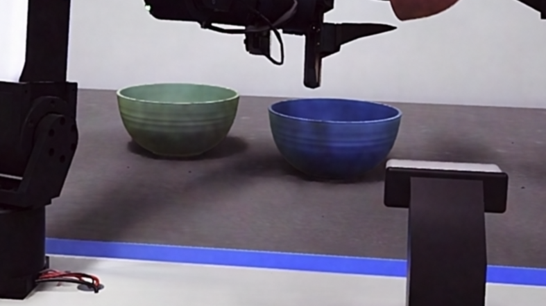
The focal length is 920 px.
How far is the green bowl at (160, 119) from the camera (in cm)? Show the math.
Physical size ≈ 13.1 cm
Edges: (122, 120), (233, 120)
Size in pixels = 233 − 122 = 111 px
Distance from the camera = focal length × physical size / size in pixels = 920 × 13.1 / 111 = 108.6 cm
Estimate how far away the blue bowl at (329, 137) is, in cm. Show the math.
Physical size ≈ 13.0 cm
Edges: (274, 139), (395, 139)
Size in pixels = 395 − 274 = 121 px
Distance from the camera = focal length × physical size / size in pixels = 920 × 13.0 / 121 = 98.8 cm
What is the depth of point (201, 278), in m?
0.688
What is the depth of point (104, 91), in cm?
153.0
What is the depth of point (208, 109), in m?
1.044
